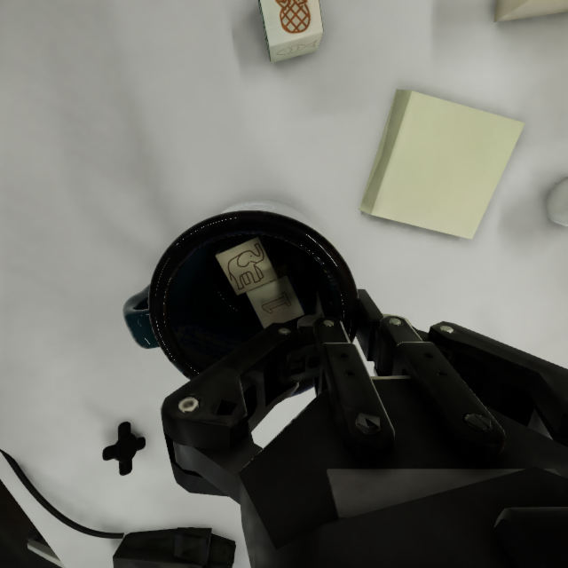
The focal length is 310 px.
Which one is more in the foreground, the black cable at (67, 522) or the small black knob at (123, 449)?
small black knob

From where this photo was taken, how far away is the spot at (560, 268) in cm? Just the number.
24.2

How far is the wooden block at (243, 253) from me, looking through this camera in cm? Just the number.
18.7

Where along the depth axis is the spot at (371, 390), counting from the camera in cm? Just the number.
8.2

Which is farther out, the spot at (317, 474) or the spot at (389, 211)?
spot at (389, 211)

Compare the depth of the spot at (242, 5) and the spot at (81, 390). Which is farther?
spot at (81, 390)

The spot at (406, 334) is how far from the wooden block at (243, 253) in cm? Just the number.
10.6

what depth is the spot at (406, 334) at
Give it in cm. Just the number.
11.6

